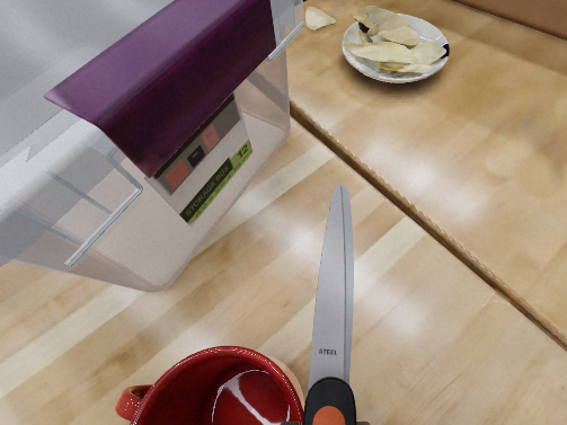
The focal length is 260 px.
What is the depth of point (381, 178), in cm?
28.5
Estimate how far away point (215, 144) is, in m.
0.20
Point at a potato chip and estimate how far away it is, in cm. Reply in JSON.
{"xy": [426, 52], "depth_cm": 33.9}
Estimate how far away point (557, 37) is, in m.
0.38
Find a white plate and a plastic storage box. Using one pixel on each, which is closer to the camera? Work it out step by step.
White plate: at (422, 25), depth ≈ 35.9 cm
Plastic storage box: at (230, 112), depth ≈ 19.4 cm
Depths: 19.4 < 35.9
Closer: plastic storage box
